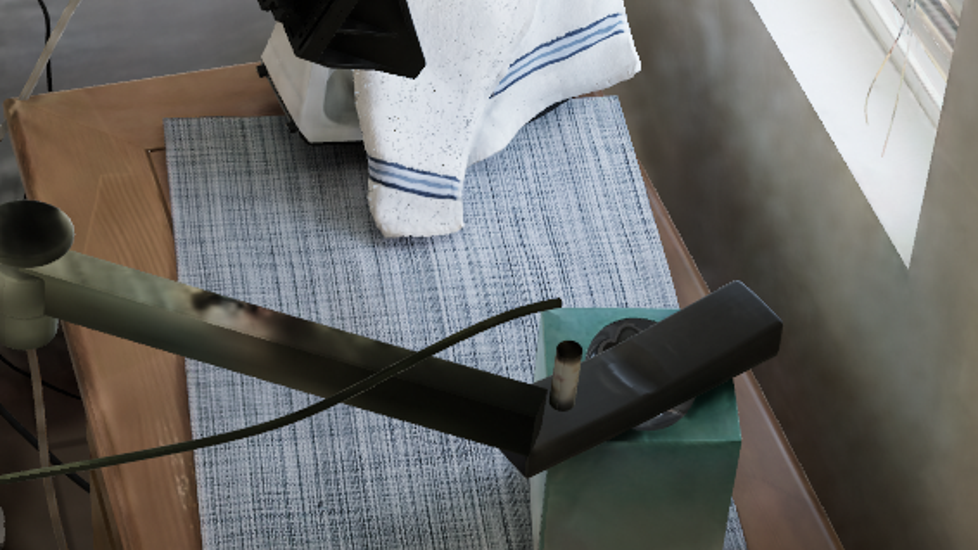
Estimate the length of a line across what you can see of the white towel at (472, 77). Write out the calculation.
Real span ~ 21.1 cm
Edges: (354, 93), (637, 56)
Apparent span = sqrt((637 - 354)**2 + (93 - 56)**2) = 285 px
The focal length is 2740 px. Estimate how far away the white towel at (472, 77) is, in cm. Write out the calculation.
Depth = focal length * real span / apparent span = 2740 * 21.1 / 285 = 202.9 cm
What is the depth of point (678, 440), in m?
1.578
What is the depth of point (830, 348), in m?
1.886
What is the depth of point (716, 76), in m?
2.026
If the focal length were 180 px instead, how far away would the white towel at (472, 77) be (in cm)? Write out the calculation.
Depth = focal length * real span / apparent span = 180 * 21.1 / 285 = 13.3 cm
